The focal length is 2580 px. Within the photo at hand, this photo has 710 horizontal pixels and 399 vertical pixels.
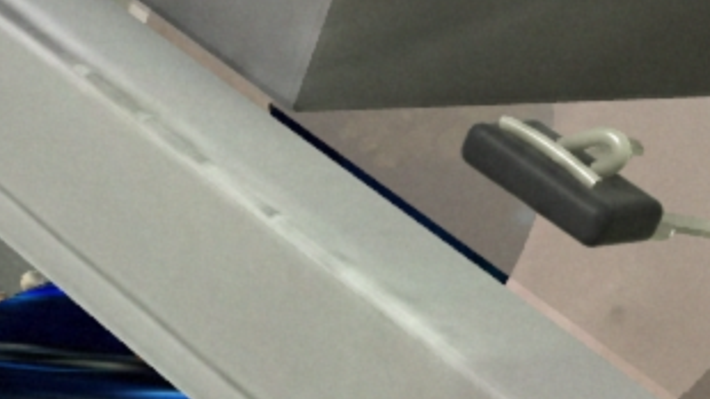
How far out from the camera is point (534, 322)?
60.7 cm

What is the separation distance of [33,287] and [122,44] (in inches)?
11.90

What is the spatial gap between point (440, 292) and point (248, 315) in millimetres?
47

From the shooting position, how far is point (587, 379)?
0.588m

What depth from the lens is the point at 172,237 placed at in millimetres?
630

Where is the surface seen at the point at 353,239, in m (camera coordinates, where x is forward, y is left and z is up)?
(0.613, 0.000, -0.010)

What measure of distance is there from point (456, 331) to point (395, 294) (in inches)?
0.68

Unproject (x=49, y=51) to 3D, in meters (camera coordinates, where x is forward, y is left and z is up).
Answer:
(0.656, 0.078, 0.038)

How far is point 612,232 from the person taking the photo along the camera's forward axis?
0.659 metres

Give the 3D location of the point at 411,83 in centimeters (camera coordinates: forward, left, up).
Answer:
(69.8, -1.5, 3.1)

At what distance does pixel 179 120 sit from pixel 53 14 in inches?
2.28

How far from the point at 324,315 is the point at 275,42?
0.325 feet

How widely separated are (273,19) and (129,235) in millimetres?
72

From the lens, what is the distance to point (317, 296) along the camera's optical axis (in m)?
0.600

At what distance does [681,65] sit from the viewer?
0.790 metres

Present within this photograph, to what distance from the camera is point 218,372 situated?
62.2cm

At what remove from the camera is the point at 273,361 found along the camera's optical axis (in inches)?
24.02

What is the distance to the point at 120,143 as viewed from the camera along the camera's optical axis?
2.101ft
